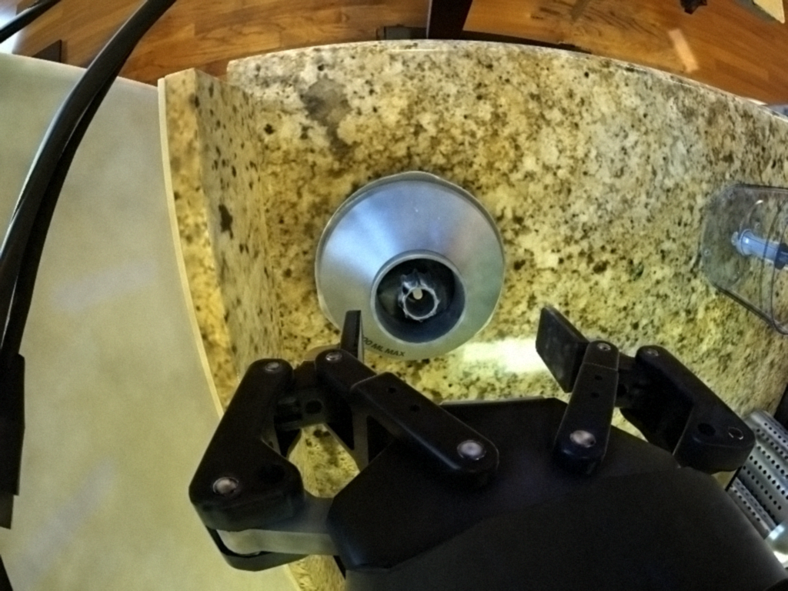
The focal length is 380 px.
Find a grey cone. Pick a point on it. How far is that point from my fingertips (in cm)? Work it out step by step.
Where the fingertips would meet: pixel (450, 320), depth ≈ 17.1 cm
Grey cone: pixel (415, 274), depth ≈ 22.2 cm
Forward = object depth − fingertip depth = 22.2 − 17.1 = 5.1 cm
Right of the fingertips ≈ -1.3 cm
Down from the fingertips ≈ -2.4 cm
Distance = √(forward² + right² + down²) = √(5.1² + (-1.3)² + (-2.4)²) = 5.8 cm
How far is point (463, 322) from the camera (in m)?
0.241
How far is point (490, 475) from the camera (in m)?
0.067
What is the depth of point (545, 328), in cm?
15.4
